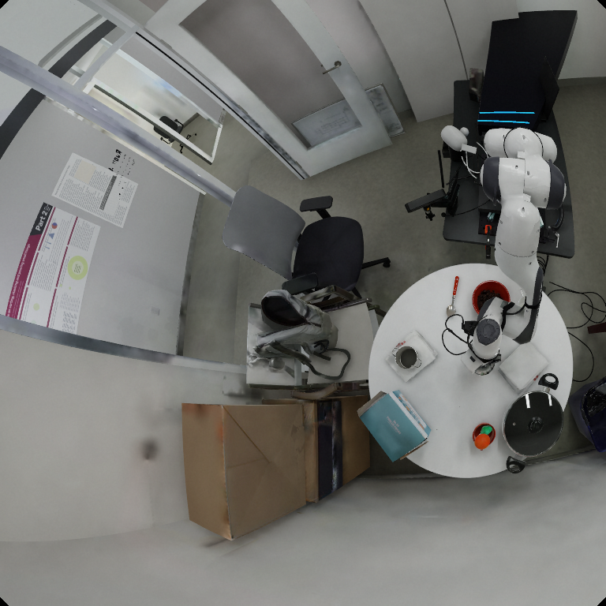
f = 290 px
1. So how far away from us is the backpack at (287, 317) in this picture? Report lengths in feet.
about 4.5 feet
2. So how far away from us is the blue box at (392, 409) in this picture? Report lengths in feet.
about 3.2 feet
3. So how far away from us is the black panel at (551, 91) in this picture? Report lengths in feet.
about 2.6 feet
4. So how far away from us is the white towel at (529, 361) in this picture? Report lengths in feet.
about 2.9 feet
